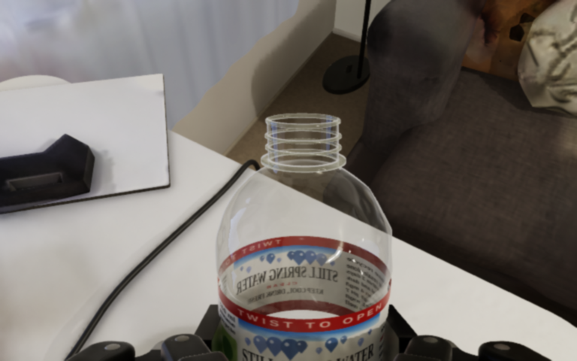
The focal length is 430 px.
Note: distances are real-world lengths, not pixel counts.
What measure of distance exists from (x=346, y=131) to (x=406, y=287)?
1.181 m

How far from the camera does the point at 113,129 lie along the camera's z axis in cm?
53.2

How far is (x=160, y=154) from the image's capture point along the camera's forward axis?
1.663 ft

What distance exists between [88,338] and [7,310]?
86 mm

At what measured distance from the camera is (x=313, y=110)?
162.5 cm

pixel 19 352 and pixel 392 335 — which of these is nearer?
pixel 392 335

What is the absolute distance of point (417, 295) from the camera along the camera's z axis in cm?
40.6

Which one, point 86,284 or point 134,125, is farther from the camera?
point 134,125

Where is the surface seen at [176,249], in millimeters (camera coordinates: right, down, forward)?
(-113, 69, 438)

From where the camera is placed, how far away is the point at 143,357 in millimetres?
129

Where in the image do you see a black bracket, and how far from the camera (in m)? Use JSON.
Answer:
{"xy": [57, 169], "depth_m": 0.467}

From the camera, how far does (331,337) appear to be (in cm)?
13.4

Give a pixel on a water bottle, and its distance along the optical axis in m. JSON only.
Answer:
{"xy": [334, 304], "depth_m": 0.131}

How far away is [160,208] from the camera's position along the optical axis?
46.8 cm

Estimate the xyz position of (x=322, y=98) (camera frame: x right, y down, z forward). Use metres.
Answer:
(0.131, -0.312, 1.662)

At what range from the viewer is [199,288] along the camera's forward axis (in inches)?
16.24

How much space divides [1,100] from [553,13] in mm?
1034

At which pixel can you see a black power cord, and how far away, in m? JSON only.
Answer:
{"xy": [89, 331], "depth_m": 0.383}

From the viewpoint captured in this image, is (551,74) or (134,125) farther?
(551,74)

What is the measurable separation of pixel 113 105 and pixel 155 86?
0.060 meters
